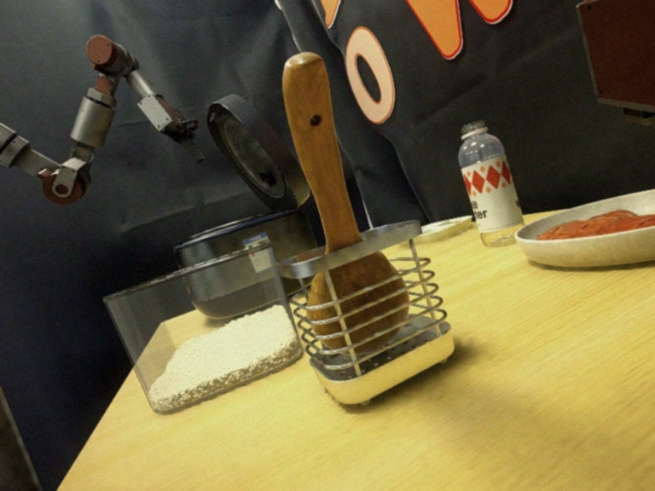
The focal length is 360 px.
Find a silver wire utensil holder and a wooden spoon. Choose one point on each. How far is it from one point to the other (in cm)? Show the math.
Silver wire utensil holder: pixel (431, 337), depth ≈ 27.5 cm
Wooden spoon: pixel (308, 86), depth ≈ 16.0 cm
Difference across the image ≈ 16.7 cm
Depth difference = 27.5 − 16.0 = 11.5 cm
Straight-line distance = √(difference across the image² + depth difference²) = √(16.7² + 11.5²) = 20.3 cm
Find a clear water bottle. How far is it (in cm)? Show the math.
Location: (497, 203)
Edge pixels: (471, 122), (507, 244)
Size in pixels = √((507 − 471)² + (244 − 122)²) = 127 px
Physical size ≈ 19.3 cm
Distance = focal length × physical size / size in pixels = 360 × 19.3 / 127 = 54.7 cm
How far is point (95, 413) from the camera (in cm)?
126.3
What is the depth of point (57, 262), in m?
1.181
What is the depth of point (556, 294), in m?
0.313
